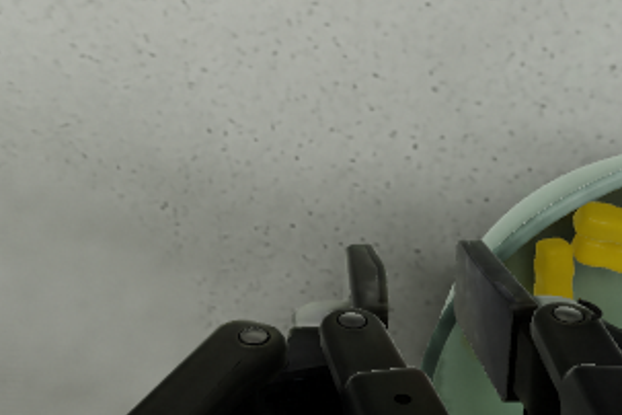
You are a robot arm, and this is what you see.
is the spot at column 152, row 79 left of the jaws yep
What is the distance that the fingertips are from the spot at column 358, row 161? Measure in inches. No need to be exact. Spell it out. four inches
